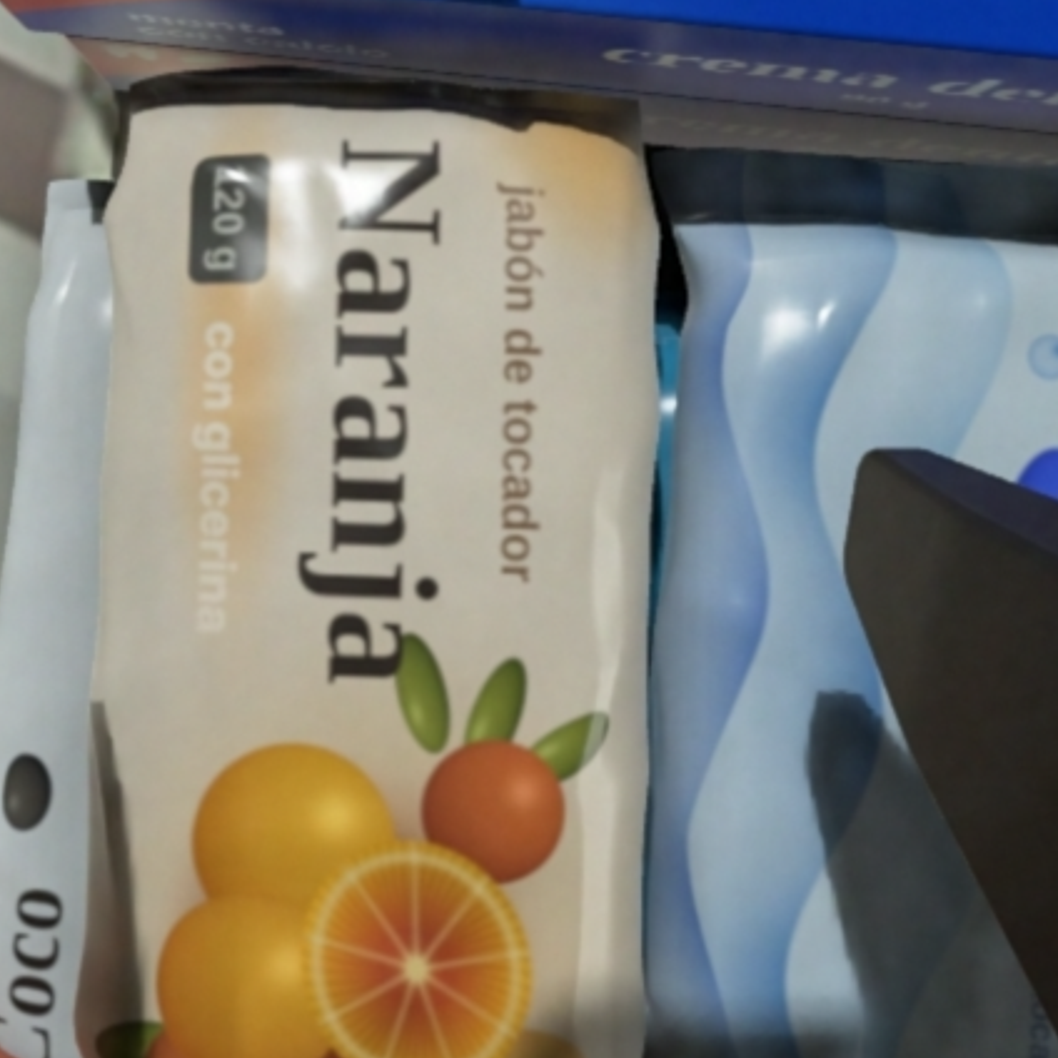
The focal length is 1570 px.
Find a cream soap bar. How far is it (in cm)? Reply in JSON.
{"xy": [328, 263], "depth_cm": 15.3}
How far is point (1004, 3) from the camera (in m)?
0.138
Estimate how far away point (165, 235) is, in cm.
15.6
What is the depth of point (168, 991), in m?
0.152
